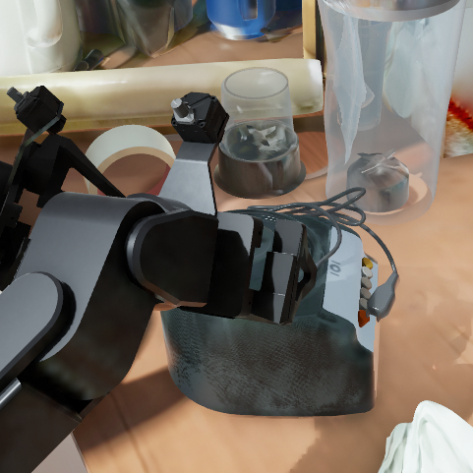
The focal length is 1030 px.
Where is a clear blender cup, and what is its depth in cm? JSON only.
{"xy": [257, 137], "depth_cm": 105.5}
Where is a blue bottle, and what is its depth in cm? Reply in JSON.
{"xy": [242, 10], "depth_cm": 130.7}
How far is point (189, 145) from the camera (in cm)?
67.3
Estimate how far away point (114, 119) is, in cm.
118.1
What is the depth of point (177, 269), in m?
0.600
